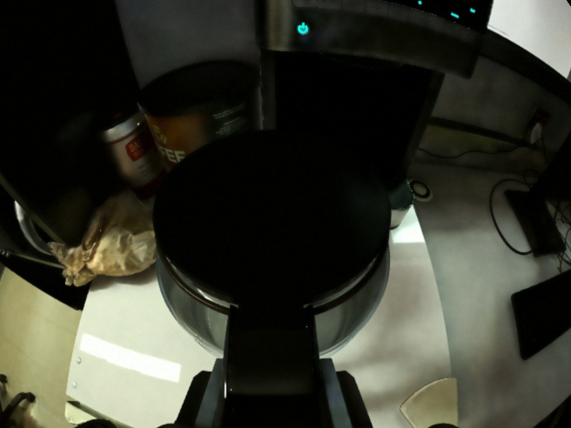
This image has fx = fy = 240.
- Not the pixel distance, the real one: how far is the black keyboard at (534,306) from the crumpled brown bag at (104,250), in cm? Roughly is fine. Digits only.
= 81
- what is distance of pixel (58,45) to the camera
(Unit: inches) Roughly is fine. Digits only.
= 6
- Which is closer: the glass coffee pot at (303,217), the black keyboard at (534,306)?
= glass coffee pot
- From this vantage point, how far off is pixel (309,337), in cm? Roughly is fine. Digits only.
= 7
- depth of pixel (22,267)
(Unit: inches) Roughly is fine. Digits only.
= 24
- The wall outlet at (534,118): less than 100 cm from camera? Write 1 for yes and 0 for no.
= 1
